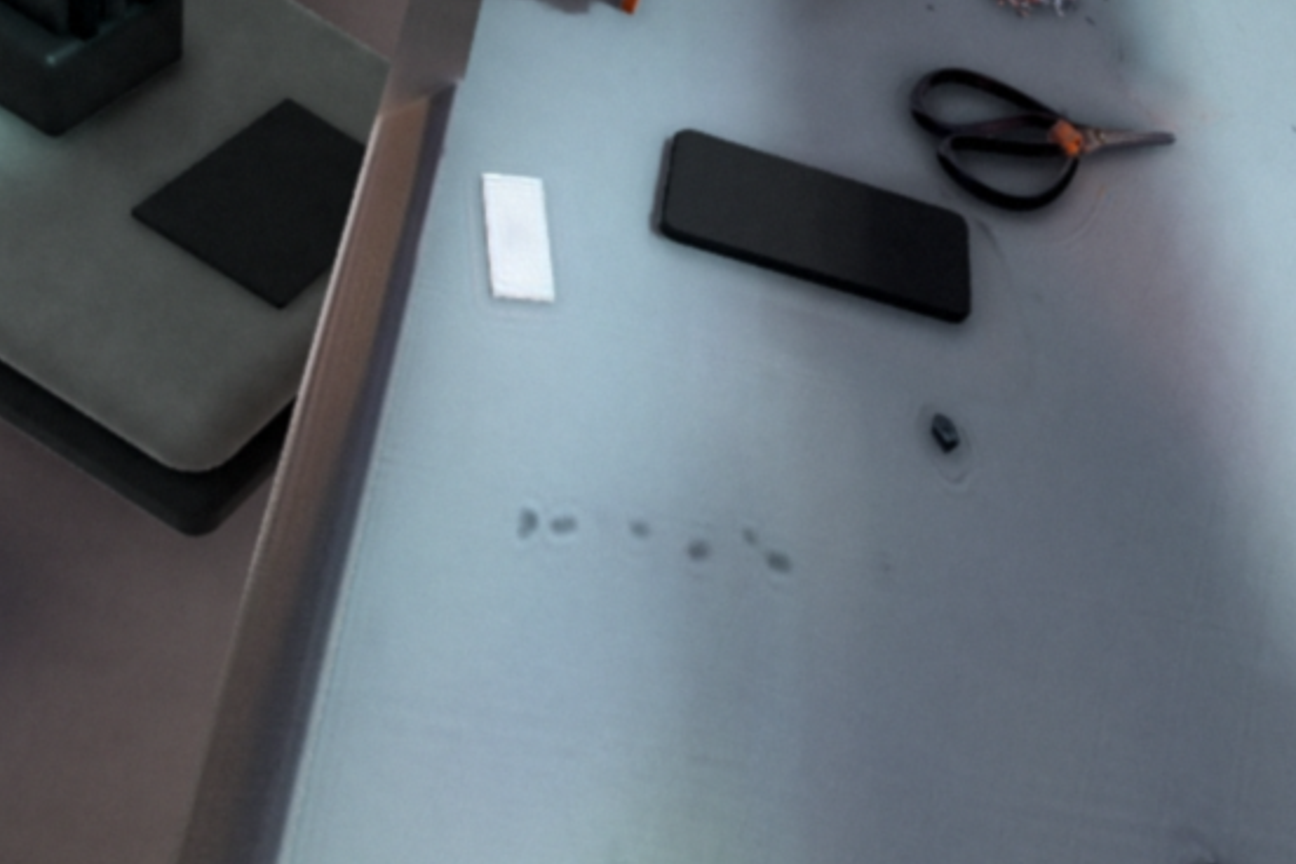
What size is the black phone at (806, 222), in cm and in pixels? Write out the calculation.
Real size: about 15.2 cm
Endpoints: (664, 180), (971, 272)
Apparent size = sqrt((971 - 664)^2 + (272 - 180)^2) = 320 px
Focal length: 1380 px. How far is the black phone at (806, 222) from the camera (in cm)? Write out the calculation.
Distance = focal length * real size / apparent size = 1380 * 15.2 / 320 = 65.5 cm
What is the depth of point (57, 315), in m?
1.049
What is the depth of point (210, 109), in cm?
121.7
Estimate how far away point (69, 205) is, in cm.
110.8
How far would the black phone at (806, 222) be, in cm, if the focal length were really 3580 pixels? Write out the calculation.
Distance = focal length * real size / apparent size = 3580 * 15.2 / 320 = 170.1 cm
